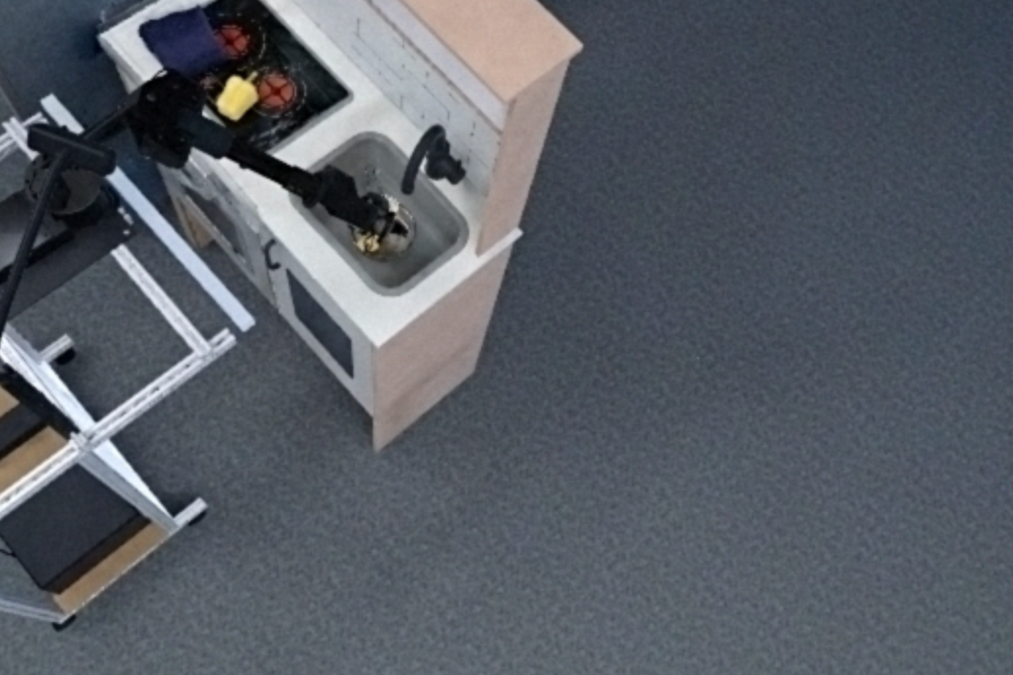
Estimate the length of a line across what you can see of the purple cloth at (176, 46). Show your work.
True span ~ 9.5 cm
Edge pixels: (157, 58), (209, 26)
Span in the image = sqrt((209 - 157)**2 + (58 - 26)**2) = 61 px
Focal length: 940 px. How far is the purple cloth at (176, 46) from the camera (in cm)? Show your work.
Distance = focal length * true span / span in the image = 940 * 9.5 / 61 = 146.4 cm
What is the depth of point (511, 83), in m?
0.970
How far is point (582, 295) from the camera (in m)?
2.126
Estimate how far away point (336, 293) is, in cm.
133.9
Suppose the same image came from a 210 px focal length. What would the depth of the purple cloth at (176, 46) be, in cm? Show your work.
Distance = focal length * true span / span in the image = 210 * 9.5 / 61 = 32.7 cm
